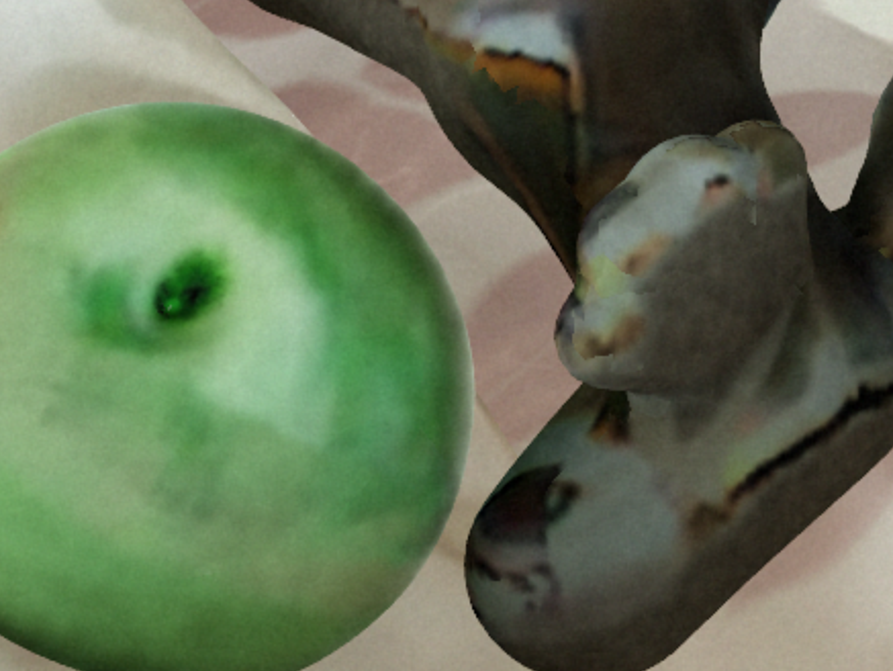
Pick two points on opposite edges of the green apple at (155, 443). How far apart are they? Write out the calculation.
Physical size ≈ 7.1 cm
Opposite edges: (80, 670), (265, 116)
Size in the image = sqrt((265 - 80)^2 + (670 - 116)^2) = 584 px
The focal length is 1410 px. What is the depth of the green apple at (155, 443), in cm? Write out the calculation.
Depth = focal length * physical size / size in the image = 1410 * 7.1 / 584 = 17.1 cm
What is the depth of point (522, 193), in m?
0.20
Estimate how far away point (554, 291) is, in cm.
24.5
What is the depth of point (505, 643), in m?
0.18
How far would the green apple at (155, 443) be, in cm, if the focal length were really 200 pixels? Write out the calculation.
Depth = focal length * physical size / size in the image = 200 * 7.1 / 584 = 2.4 cm
